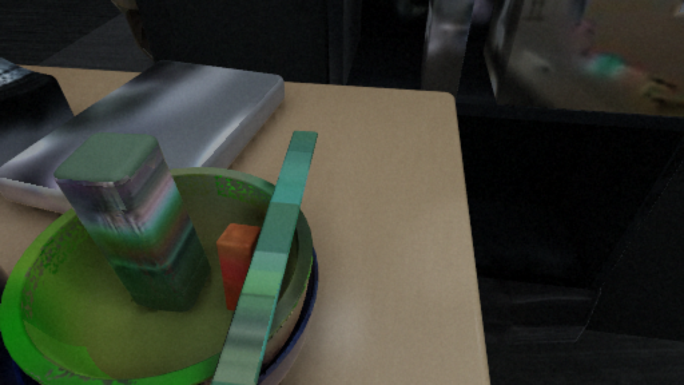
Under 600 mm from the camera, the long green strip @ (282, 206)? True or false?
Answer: True.
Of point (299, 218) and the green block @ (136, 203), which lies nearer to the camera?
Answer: The green block @ (136, 203).
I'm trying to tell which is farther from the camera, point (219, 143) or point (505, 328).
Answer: Point (505, 328).
